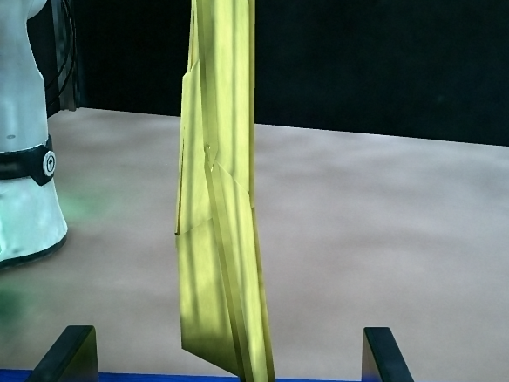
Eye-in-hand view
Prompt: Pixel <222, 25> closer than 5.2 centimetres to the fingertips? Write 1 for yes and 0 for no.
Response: 0

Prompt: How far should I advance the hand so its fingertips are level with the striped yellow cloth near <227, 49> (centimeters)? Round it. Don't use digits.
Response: four centimetres

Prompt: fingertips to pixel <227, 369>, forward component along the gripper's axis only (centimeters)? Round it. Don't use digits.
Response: five centimetres

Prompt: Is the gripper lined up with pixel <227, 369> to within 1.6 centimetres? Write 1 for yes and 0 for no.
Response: 0

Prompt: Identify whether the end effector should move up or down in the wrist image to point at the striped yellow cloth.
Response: up

